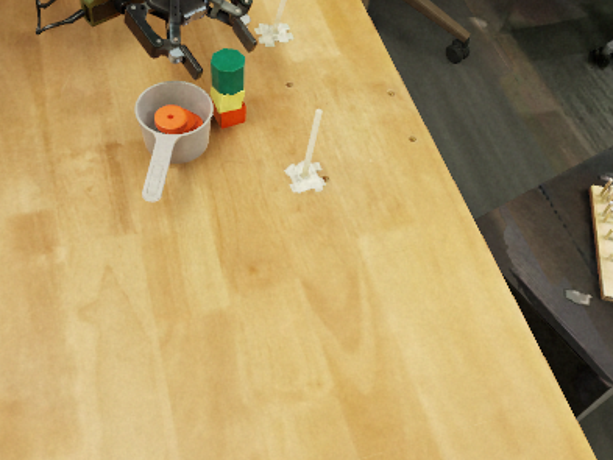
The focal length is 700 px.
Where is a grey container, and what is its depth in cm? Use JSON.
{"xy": [161, 142], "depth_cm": 75.4}
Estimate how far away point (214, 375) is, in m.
0.666
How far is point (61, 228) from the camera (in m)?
0.744
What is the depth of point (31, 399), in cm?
63.3
